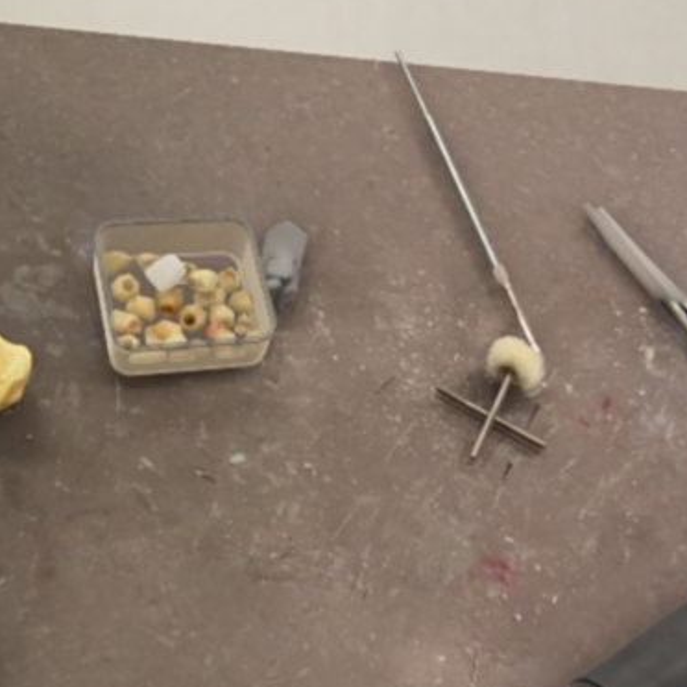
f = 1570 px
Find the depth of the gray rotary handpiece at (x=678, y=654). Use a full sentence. The z-distance from the camera to the gray rotary handpiece at (x=678, y=654) is 44.0 centimeters.
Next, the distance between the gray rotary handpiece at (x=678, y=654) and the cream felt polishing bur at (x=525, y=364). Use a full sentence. The vector from the gray rotary handpiece at (x=678, y=654) to the cream felt polishing bur at (x=525, y=364) has a length of 10.7 centimeters.
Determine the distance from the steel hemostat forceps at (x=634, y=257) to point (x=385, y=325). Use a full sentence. distance from the steel hemostat forceps at (x=634, y=257) to point (x=385, y=325) is roughly 9.8 centimeters
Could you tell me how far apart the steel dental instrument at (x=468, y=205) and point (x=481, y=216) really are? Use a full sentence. The vector from the steel dental instrument at (x=468, y=205) to point (x=481, y=216) has a length of 0.8 centimeters.
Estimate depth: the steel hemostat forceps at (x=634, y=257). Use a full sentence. Looking through the camera, the steel hemostat forceps at (x=634, y=257) is about 54.9 centimeters away.
